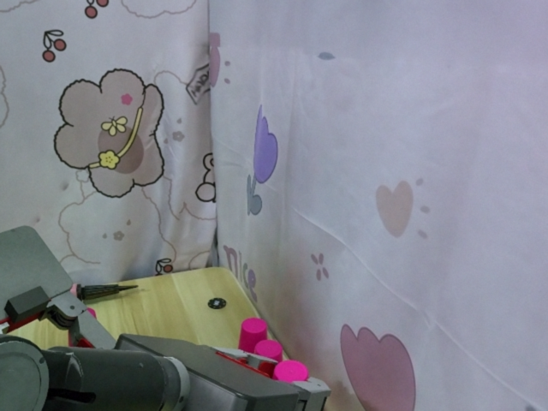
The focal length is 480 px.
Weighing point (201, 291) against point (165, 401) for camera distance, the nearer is point (165, 401).
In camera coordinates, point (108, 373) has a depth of 298 millimeters.
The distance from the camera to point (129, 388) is 311 millimeters.
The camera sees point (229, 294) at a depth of 1050 millimeters.
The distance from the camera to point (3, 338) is 253 millimeters.
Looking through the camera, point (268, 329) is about 944 millimeters away.
